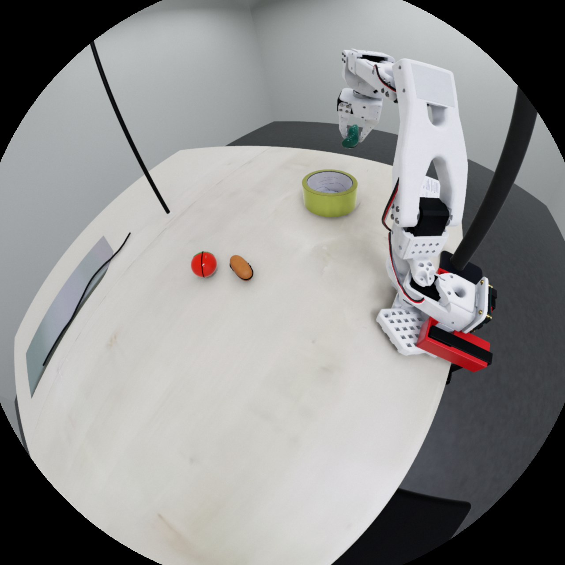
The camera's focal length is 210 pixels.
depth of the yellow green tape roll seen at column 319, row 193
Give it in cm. 31.5
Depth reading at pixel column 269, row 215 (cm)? 37.4
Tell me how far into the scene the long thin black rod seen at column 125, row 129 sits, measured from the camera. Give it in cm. 27.2
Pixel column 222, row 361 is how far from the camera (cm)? 23.5
